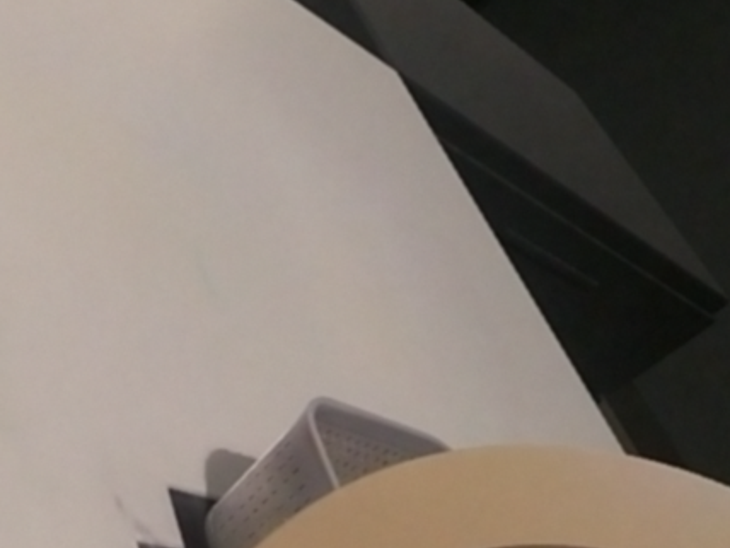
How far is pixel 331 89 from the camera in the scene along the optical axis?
2.833 ft

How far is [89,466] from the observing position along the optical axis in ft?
1.20

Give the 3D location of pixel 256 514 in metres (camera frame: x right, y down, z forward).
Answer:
(-0.035, 0.078, 0.375)

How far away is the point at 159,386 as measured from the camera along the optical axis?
1.404ft

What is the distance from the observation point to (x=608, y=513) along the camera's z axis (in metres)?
0.16

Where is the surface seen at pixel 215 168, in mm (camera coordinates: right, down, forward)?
(-78, -55, 605)

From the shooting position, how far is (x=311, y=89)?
825 mm

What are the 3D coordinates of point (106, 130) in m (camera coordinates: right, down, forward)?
(-0.120, -0.067, 0.536)

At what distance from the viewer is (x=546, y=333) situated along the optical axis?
859 millimetres

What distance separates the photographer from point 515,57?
74.66 inches

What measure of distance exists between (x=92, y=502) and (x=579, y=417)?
48.5 cm

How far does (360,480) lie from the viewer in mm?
161

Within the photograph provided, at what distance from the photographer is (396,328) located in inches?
25.51
